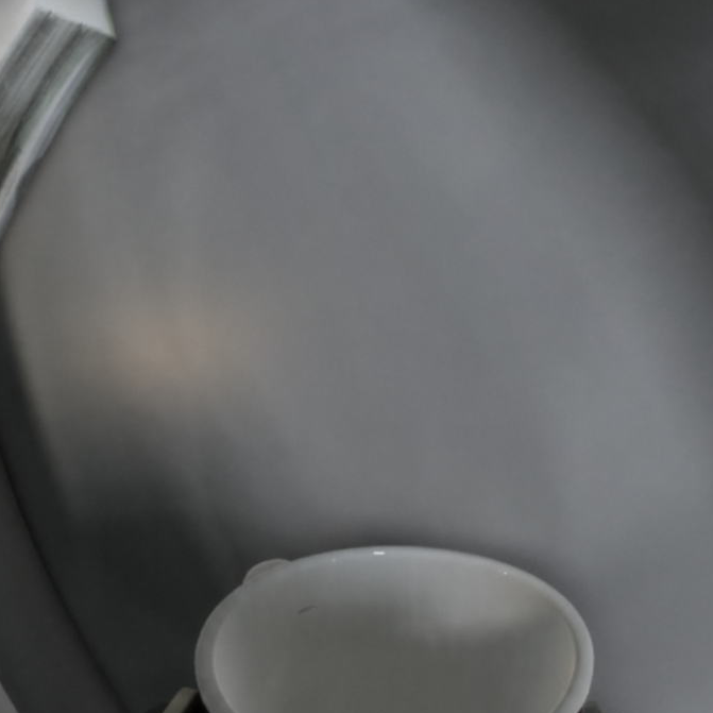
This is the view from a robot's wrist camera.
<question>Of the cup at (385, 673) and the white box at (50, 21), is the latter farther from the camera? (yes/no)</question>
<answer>yes</answer>
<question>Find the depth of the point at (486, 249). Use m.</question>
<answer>About 0.115m from the camera.</answer>
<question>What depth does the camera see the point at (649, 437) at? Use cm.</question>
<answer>The camera is 9.9cm from the point at (649, 437).</answer>
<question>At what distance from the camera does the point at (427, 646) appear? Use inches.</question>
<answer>5.0in.</answer>
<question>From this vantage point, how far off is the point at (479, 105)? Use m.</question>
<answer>0.112m, roughly.</answer>
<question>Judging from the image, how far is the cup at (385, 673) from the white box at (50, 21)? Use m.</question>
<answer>The distance is about 0.285m.</answer>
